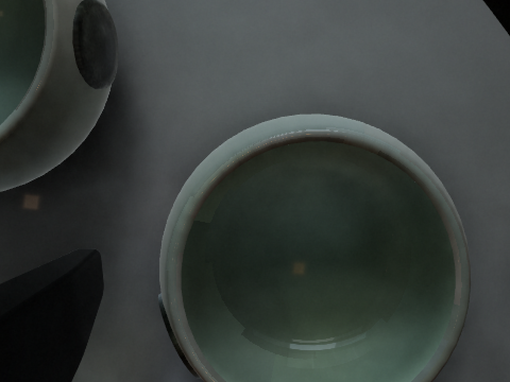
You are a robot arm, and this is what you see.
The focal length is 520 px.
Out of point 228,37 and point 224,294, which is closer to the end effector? point 224,294
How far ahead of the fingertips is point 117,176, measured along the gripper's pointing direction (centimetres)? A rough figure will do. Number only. 3
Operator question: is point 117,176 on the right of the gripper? No.
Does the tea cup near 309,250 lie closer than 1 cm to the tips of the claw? No.
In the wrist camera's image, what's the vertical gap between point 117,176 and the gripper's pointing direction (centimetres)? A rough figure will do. 1 up
